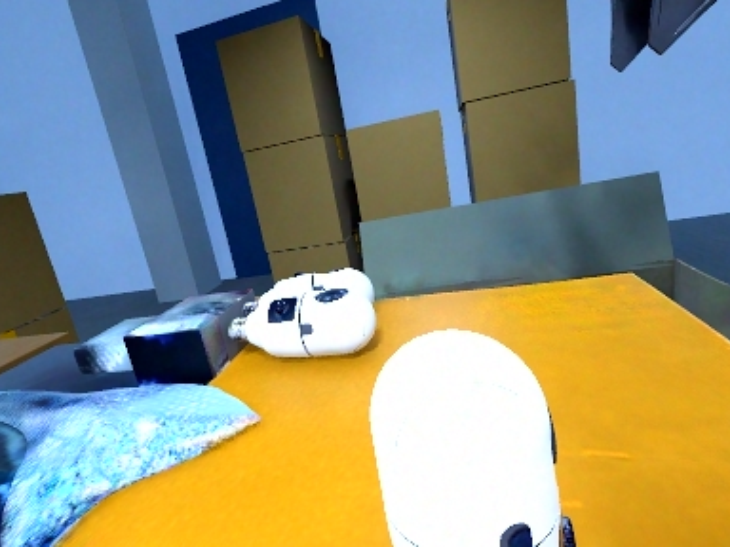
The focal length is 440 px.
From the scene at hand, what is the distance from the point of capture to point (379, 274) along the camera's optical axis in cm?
116.7

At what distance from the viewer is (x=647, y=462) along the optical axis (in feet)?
0.834

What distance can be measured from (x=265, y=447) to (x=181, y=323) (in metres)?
0.204

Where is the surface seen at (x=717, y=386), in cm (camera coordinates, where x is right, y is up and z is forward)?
(23.3, -7.6, 31.1)

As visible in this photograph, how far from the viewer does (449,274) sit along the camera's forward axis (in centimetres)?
113.3

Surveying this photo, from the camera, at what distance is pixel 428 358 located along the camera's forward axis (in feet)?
0.520

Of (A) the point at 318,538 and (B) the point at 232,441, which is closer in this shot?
(A) the point at 318,538

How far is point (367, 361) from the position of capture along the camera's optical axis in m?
0.427

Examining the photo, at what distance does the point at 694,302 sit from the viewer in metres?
0.962

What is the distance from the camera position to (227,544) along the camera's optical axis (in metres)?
0.237

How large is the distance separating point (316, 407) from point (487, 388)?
0.786 feet

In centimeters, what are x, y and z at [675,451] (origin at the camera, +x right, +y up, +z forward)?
(17.3, -10.0, 26.0)

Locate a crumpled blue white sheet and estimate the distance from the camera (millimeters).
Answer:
(82,460), 314 millimeters

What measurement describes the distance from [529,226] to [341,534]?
0.996 m

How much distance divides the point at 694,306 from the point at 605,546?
0.947m

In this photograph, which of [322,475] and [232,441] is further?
[232,441]

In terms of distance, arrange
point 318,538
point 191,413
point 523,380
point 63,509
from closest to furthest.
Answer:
point 523,380 → point 318,538 → point 63,509 → point 191,413

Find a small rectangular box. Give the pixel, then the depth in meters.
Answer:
(185, 356), 0.442 meters

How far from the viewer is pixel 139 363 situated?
455 millimetres
